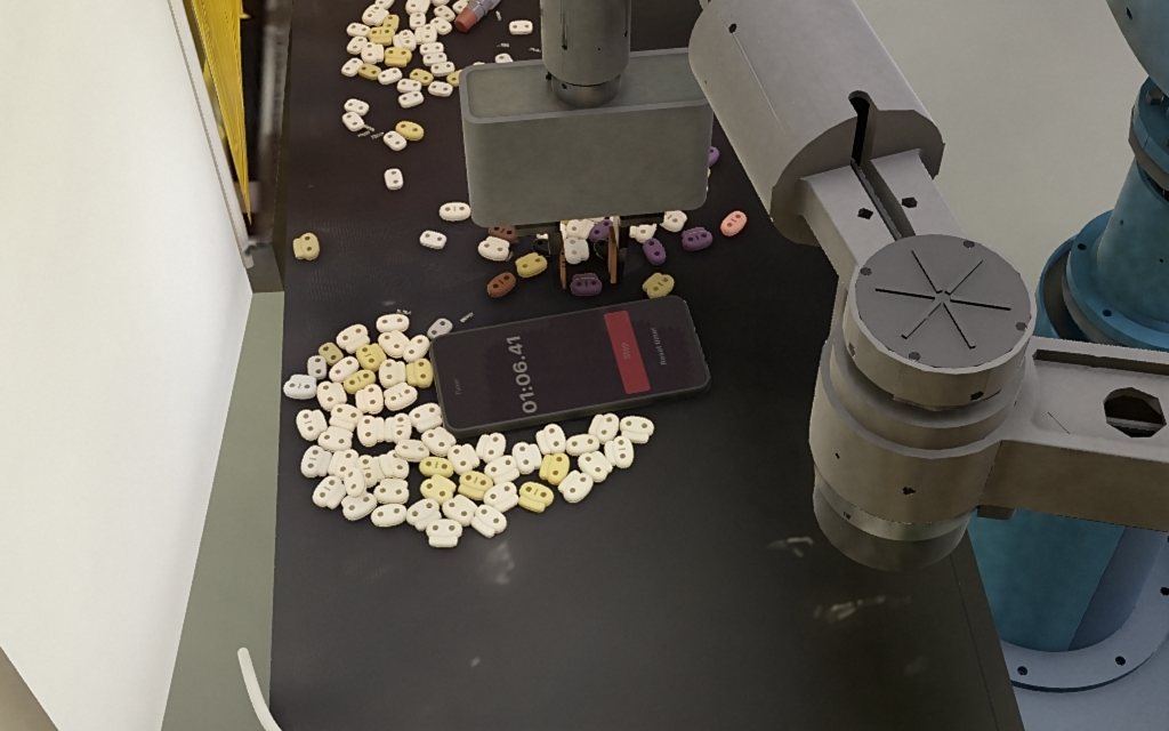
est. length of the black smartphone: 6 inches.
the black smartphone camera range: 36 inches.
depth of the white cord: 33 inches.
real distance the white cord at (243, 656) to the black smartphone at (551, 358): 10 inches.
